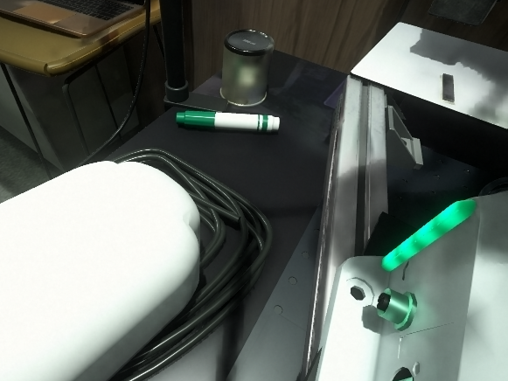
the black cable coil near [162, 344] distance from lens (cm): 19
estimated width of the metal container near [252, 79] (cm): 6
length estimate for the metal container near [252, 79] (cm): 9
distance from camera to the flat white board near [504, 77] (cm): 34
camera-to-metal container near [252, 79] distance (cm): 35
